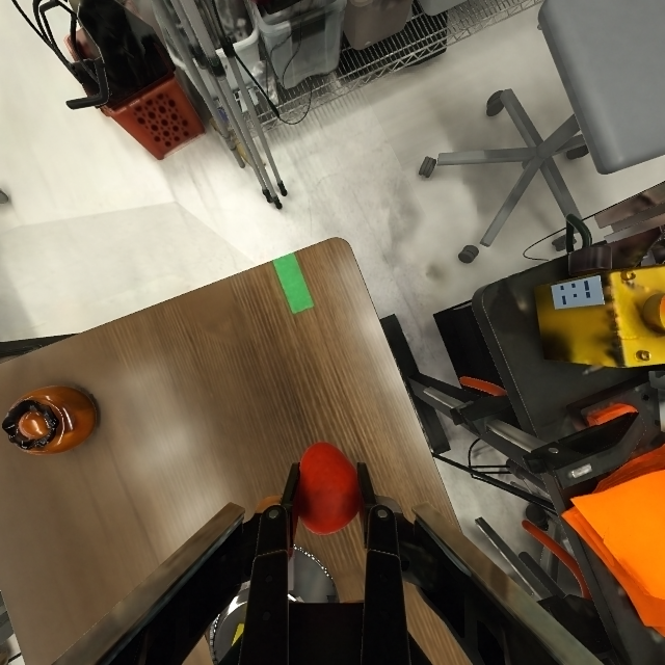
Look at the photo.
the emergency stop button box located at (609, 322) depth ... 16 cm
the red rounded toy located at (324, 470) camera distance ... 12 cm
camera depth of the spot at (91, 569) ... 21 cm
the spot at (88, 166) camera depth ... 94 cm
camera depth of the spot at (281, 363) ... 21 cm
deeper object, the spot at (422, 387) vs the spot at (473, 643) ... the spot at (422, 387)
